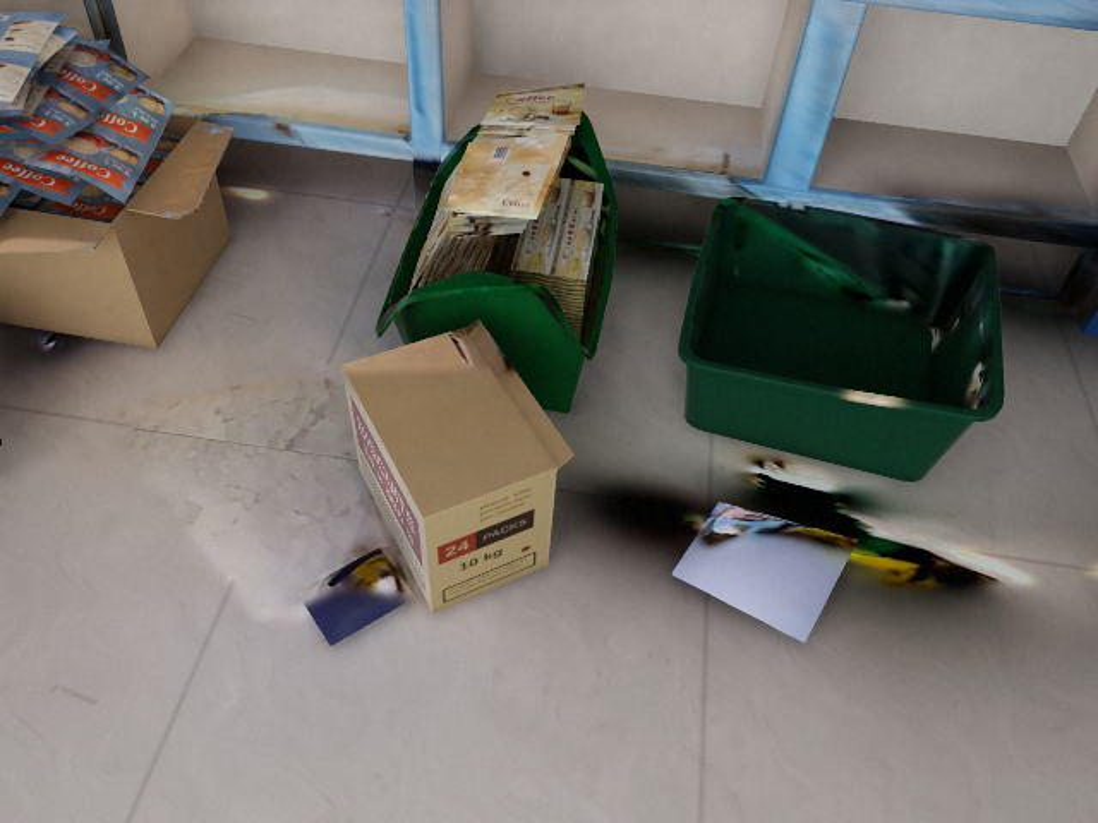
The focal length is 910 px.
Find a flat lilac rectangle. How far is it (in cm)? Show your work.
Pixel: (779, 582)
Edges: (703, 526), (830, 591)
Apparent span = sqrt((830 - 703)**2 + (591 - 526)**2) = 143 px
Real span ~ 18.1 cm
Distance from the camera = focal length * real span / apparent span = 910 * 18.1 / 143 = 115.2 cm
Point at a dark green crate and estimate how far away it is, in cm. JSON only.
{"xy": [856, 372], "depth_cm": 149.2}
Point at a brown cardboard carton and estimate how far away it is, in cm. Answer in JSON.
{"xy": [498, 551], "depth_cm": 112.4}
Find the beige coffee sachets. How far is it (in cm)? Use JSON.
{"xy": [503, 182], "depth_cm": 118.2}
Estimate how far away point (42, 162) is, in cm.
120.9
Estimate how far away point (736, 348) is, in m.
1.514
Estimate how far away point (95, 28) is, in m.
1.496
